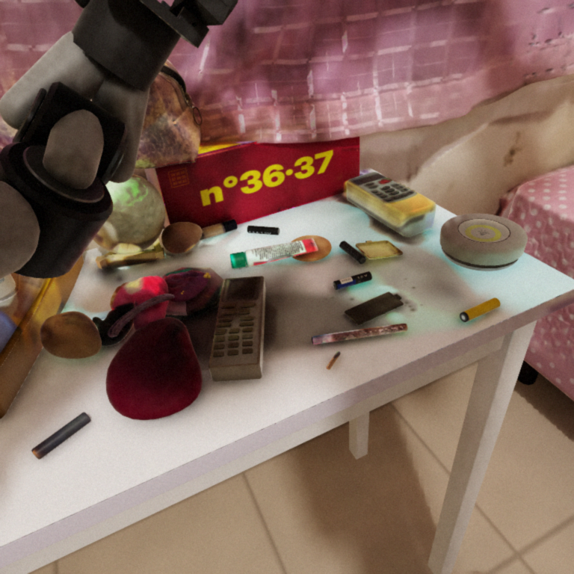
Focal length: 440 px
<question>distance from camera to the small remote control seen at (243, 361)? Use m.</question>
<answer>~0.383 meters</answer>
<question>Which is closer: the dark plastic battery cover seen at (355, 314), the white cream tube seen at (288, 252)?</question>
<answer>the dark plastic battery cover</answer>
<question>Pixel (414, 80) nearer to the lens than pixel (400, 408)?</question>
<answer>yes</answer>
